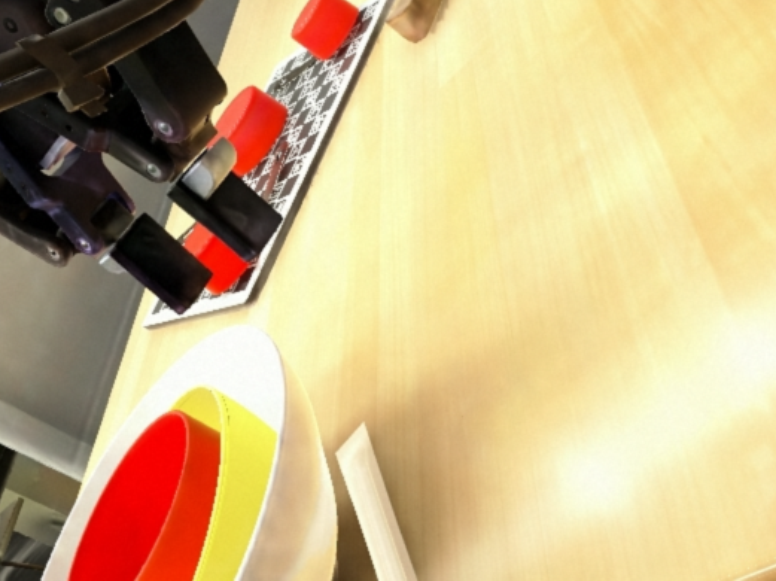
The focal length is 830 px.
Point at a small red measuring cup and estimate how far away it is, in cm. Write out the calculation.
Location: (331, 20)
Edges: (290, 33), (328, 58)
Apparent span = √((328 − 290)² + (58 − 33)²) = 45 px
Physical span ≈ 3.8 cm
Distance from the camera = focal length × physical span ÷ apparent span = 830 × 3.8 ÷ 45 = 70.1 cm
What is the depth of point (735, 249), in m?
0.261
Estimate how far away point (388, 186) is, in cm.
49.1
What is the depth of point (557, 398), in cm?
28.7
